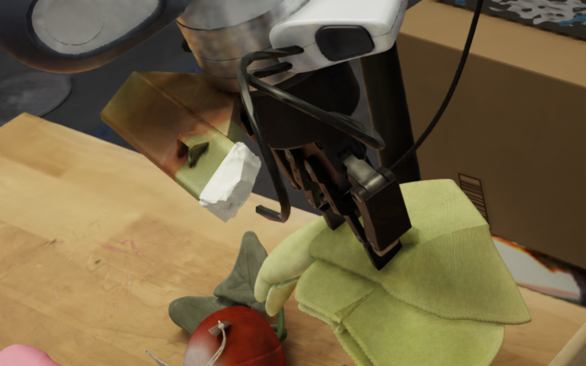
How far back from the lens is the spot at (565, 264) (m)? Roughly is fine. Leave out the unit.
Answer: 1.9
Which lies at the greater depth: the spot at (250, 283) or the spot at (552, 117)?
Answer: spot at (552, 117)
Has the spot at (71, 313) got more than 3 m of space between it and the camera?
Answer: nope
